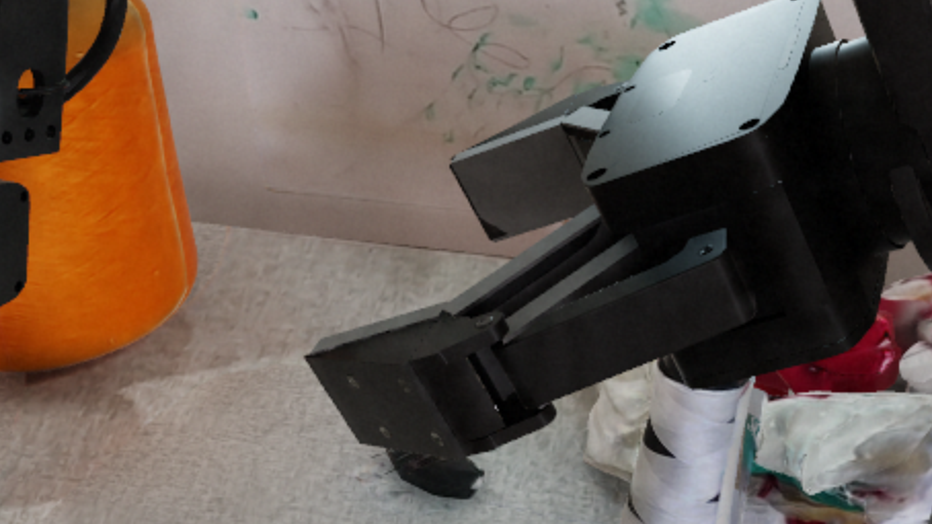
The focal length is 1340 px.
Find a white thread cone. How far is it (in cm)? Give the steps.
Location: (707, 440)
Endpoints: (632, 479), (732, 504)
Span in pixels = √((732 − 632)² + (504 − 479)²) = 103 px
Actual span ≈ 4.2 cm
Distance = focal length × actual span ÷ span in pixels = 1340 × 4.2 ÷ 103 = 54.6 cm
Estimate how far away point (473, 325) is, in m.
0.277
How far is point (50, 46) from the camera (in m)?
0.451
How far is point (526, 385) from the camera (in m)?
0.278
